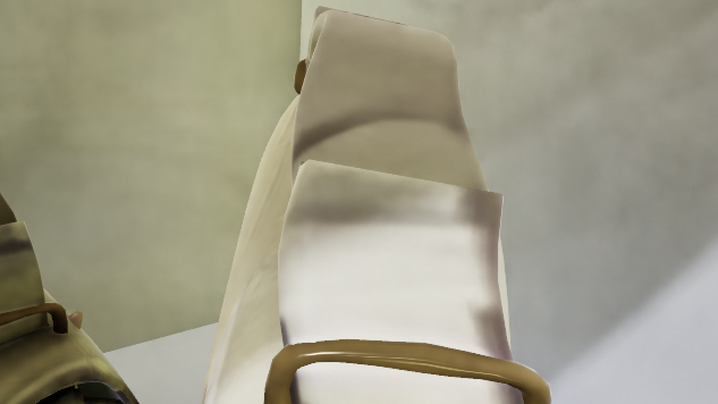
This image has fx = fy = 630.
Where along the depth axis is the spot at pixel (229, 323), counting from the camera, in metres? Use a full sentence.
The spot at pixel (229, 323) is at a depth of 0.105 m.

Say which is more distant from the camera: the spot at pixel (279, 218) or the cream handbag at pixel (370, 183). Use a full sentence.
Between the spot at pixel (279, 218) and the cream handbag at pixel (370, 183), the more distant from the lens is the spot at pixel (279, 218).

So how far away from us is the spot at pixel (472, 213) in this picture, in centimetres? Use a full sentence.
The spot at pixel (472, 213) lies at roughly 7.6 cm from the camera.

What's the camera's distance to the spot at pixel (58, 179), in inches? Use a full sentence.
The z-distance from the camera to the spot at pixel (58, 179) is 13.5 in.

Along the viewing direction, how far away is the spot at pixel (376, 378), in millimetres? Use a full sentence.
Relative to the camera, the spot at pixel (376, 378) sits at a depth of 65 mm.

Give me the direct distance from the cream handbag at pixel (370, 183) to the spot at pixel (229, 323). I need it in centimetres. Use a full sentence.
distance from the cream handbag at pixel (370, 183) to the spot at pixel (229, 323) is roughly 4.5 cm

